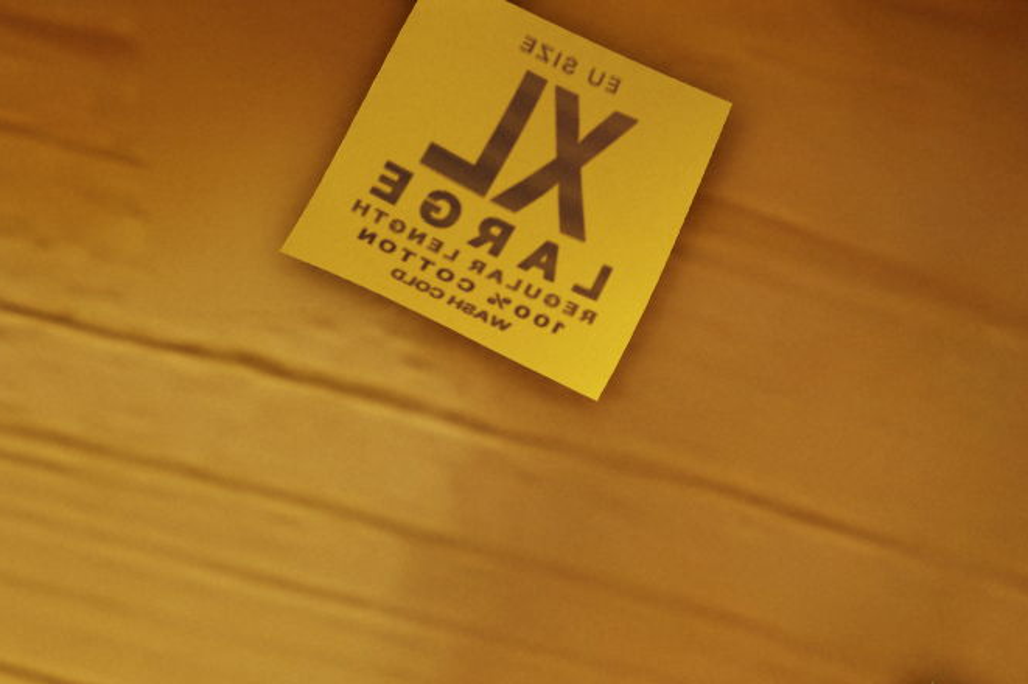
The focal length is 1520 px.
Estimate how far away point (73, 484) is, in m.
0.162
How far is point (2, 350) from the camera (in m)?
0.164
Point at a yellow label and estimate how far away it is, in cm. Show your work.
Location: (456, 168)
Edges: (359, 108), (669, 254)
Apparent size = √((669 − 359)² + (254 − 108)²) = 343 px
True size ≈ 3.8 cm
Depth = focal length × true size ÷ apparent size = 1520 × 3.8 ÷ 343 = 16.8 cm
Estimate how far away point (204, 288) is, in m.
0.167
